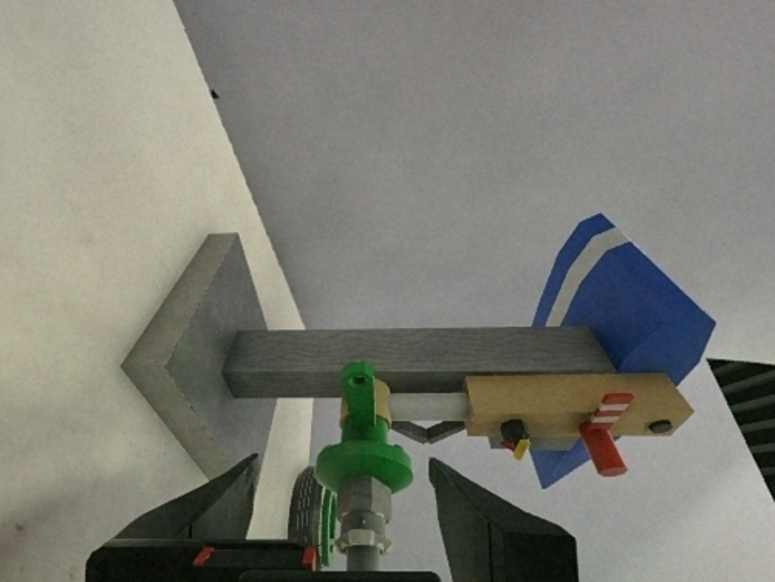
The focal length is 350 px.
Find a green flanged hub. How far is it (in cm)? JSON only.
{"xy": [370, 482], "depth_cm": 20.3}
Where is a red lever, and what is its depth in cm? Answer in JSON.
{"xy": [608, 463], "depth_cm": 21.0}
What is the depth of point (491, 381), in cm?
24.8
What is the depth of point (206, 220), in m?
0.305
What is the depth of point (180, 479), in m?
0.258
